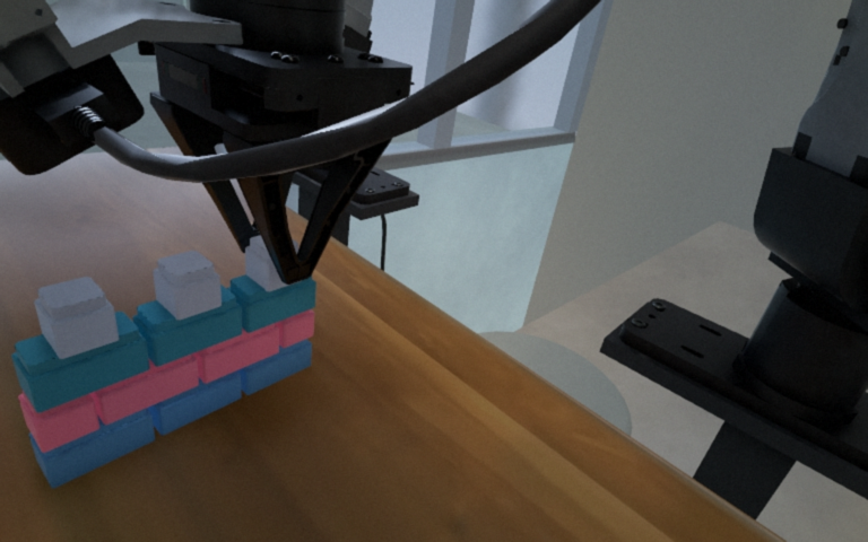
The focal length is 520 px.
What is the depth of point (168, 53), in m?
0.194
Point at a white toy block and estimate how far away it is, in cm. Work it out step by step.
Pixel: (179, 278)
Endpoints: (156, 292), (220, 276)
Apparent size = √((220 − 156)² + (292 − 276)²) = 66 px
Physical size ≈ 2.8 cm
Distance from the camera = focal length × physical size / apparent size = 520 × 2.8 / 66 = 22.1 cm
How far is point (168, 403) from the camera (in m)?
0.235
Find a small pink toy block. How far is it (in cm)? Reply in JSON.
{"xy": [70, 425], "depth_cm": 20.2}
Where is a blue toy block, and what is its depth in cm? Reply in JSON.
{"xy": [132, 435], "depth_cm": 22.5}
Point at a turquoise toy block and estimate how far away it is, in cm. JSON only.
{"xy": [45, 386], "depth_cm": 18.8}
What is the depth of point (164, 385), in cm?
22.7
